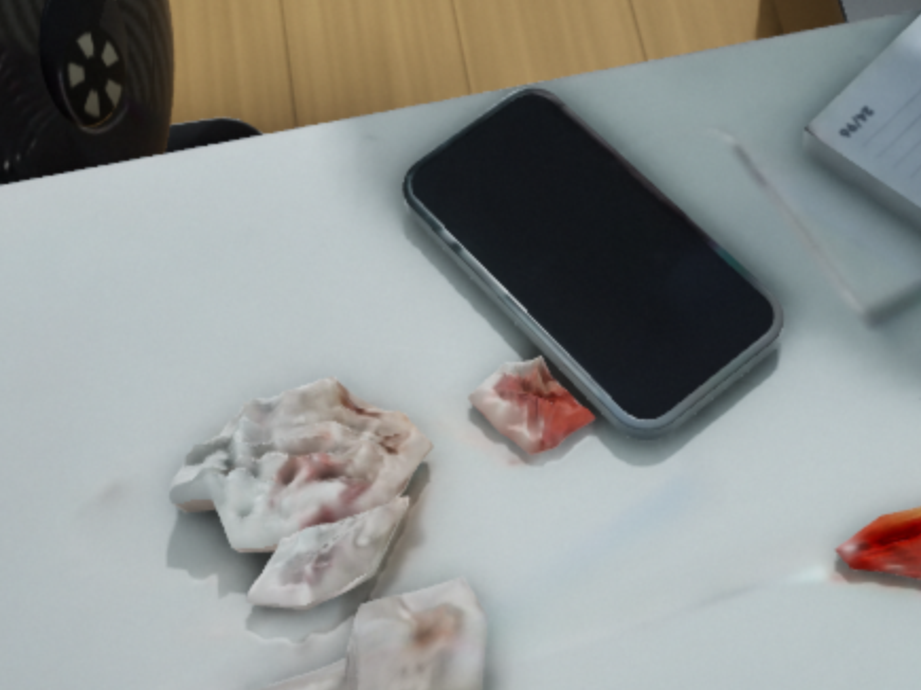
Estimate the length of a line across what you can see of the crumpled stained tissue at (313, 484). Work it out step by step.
True size: about 7.7 cm
Edge pixels: (238, 550), (399, 410)
Size in the image = sqrt((399 - 238)^2 + (550 - 410)^2) = 213 px
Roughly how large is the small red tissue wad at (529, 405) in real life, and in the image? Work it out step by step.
True size: about 3.6 cm
Edge pixels: (497, 369), (562, 442)
Size in the image = sqrt((562 - 497)^2 + (442 - 369)^2) = 98 px
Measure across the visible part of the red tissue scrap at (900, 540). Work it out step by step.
True size: about 2.3 cm
Edge pixels: (894, 512), (910, 577)
Size in the image = sqrt((910 - 894)^2 + (577 - 512)^2) = 67 px
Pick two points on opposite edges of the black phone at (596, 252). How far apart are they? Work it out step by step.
True size: about 7.9 cm
Edge pixels: (519, 327), (660, 192)
Size in the image = sqrt((660 - 519)^2 + (327 - 192)^2) = 195 px
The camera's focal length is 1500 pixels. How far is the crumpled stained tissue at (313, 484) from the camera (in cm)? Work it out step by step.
Depth = focal length * true size / size in the image = 1500 * 7.7 / 213 = 54.2 cm
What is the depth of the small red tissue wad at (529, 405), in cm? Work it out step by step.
Depth = focal length * true size / size in the image = 1500 * 3.6 / 98 = 55.1 cm
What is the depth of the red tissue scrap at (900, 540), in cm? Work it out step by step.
Depth = focal length * true size / size in the image = 1500 * 2.3 / 67 = 51.5 cm
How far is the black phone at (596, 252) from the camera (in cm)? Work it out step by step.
Depth = focal length * true size / size in the image = 1500 * 7.9 / 195 = 60.8 cm
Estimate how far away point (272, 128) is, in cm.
160.7
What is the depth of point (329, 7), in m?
1.674
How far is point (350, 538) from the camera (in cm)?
52.4
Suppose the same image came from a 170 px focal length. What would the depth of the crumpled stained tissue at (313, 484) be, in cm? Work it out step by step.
Depth = focal length * true size / size in the image = 170 * 7.7 / 213 = 6.1 cm
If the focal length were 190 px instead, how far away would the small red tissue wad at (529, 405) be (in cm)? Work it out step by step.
Depth = focal length * true size / size in the image = 190 * 3.6 / 98 = 7.0 cm
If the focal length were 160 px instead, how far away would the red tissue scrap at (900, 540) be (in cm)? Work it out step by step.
Depth = focal length * true size / size in the image = 160 * 2.3 / 67 = 5.5 cm
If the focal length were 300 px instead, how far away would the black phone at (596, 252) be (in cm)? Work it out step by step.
Depth = focal length * true size / size in the image = 300 * 7.9 / 195 = 12.2 cm
